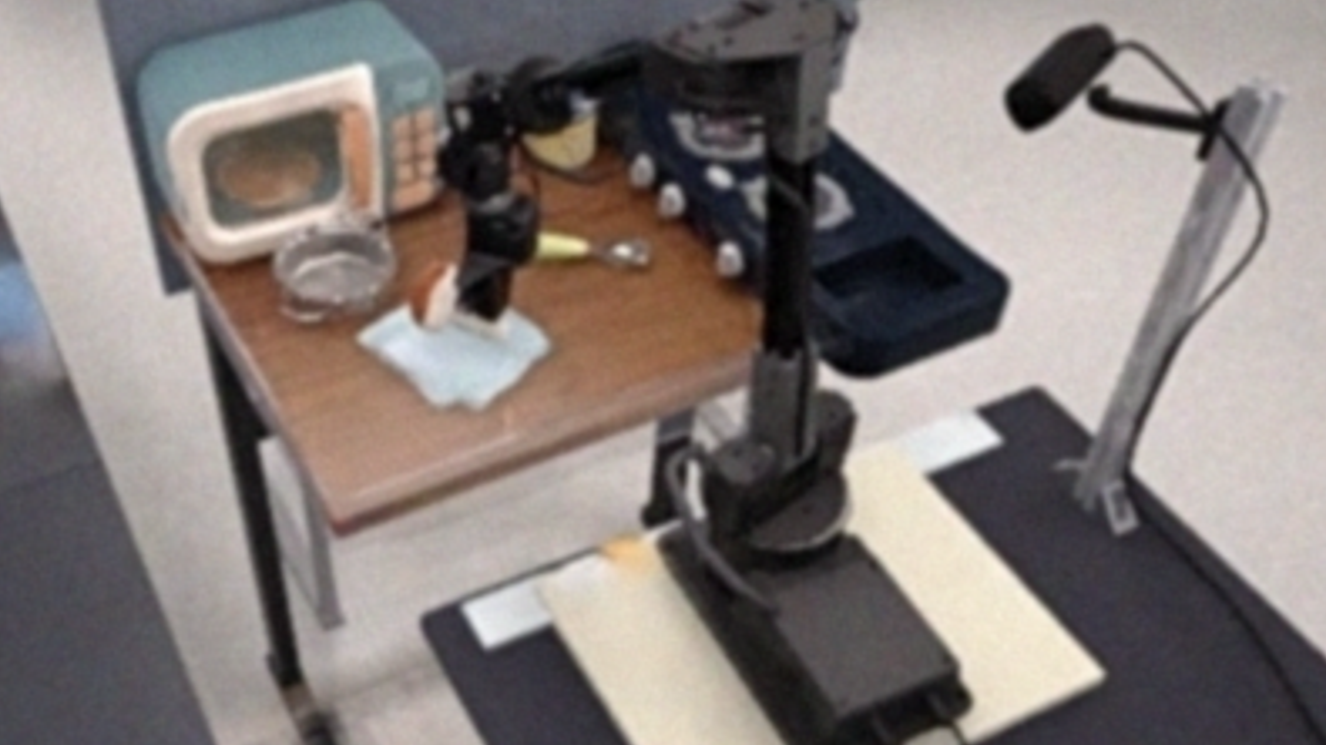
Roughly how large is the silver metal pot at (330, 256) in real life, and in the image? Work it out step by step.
Real span: about 9.7 cm
Edges: (282, 285), (395, 257)
Span in the image = sqrt((395 - 282)^2 + (285 - 257)^2) = 116 px
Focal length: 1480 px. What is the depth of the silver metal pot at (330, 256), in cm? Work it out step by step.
Distance from the camera = focal length * real span / span in the image = 1480 * 9.7 / 116 = 123.8 cm
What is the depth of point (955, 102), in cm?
263.3
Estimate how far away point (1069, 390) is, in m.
2.126
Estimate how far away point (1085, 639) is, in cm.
99.0
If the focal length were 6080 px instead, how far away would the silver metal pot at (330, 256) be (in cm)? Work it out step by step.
Distance from the camera = focal length * real span / span in the image = 6080 * 9.7 / 116 = 508.4 cm
